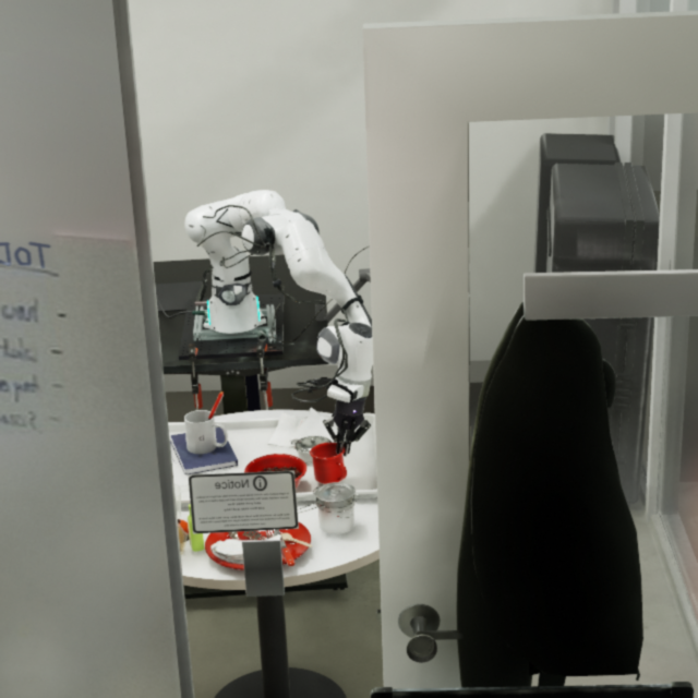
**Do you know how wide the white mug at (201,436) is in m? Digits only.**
0.11

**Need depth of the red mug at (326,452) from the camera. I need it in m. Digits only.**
3.82

